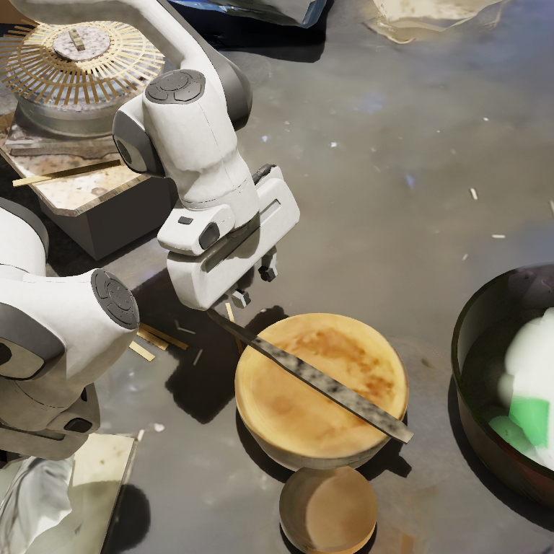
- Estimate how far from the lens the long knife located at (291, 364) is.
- 118.9 centimetres
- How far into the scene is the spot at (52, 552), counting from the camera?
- 109.7 centimetres
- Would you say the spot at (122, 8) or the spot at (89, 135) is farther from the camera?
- The spot at (89, 135)
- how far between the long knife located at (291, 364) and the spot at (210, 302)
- 18.8 centimetres
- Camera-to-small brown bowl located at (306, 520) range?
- 109.7 centimetres
